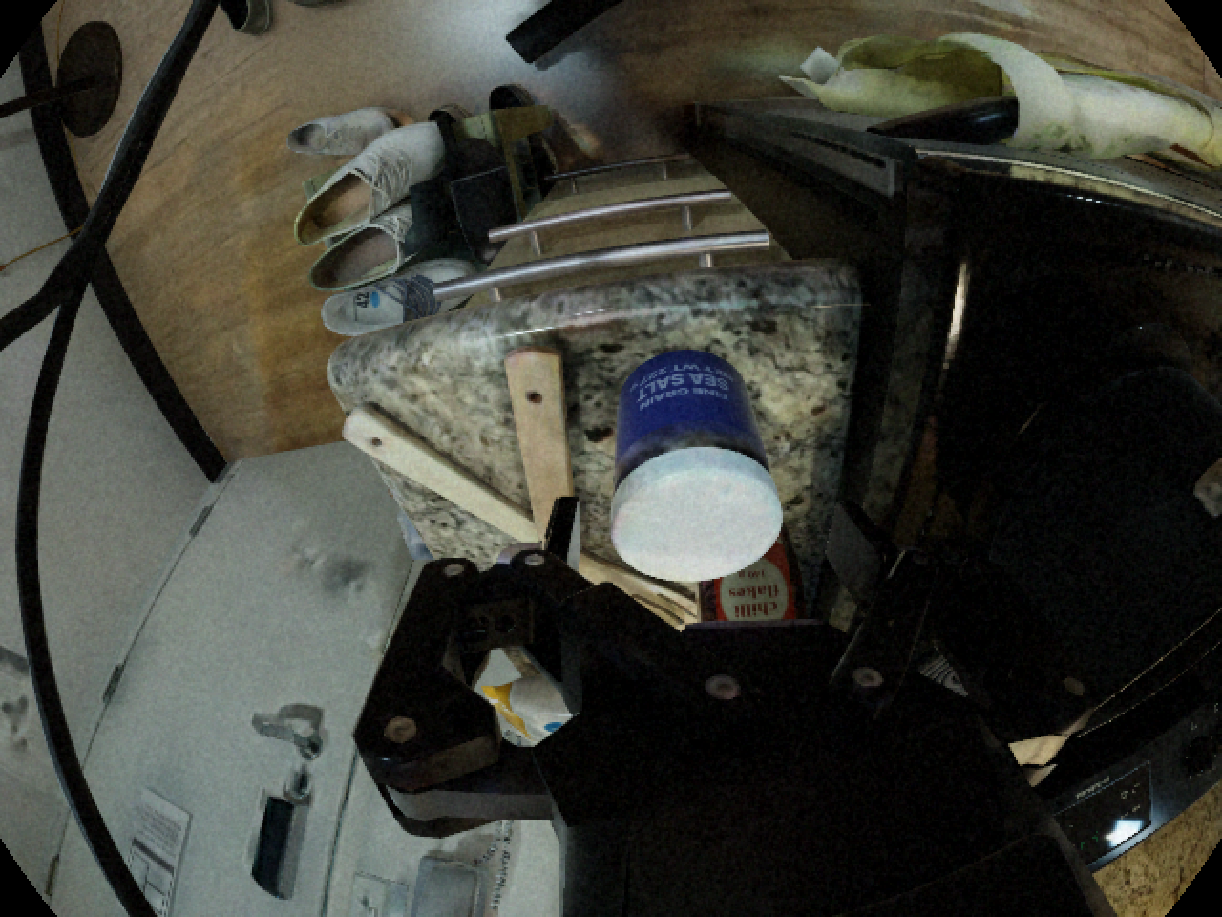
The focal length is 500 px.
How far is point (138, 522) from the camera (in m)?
1.043
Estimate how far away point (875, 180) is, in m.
0.171
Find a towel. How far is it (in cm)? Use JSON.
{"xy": [932, 62], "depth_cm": 18.3}
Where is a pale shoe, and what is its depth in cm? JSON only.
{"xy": [377, 245], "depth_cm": 55.4}
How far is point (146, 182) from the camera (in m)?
0.782
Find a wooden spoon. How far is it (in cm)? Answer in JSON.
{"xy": [407, 449], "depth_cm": 25.3}
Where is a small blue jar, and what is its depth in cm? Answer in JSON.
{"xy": [676, 415], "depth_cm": 18.5}
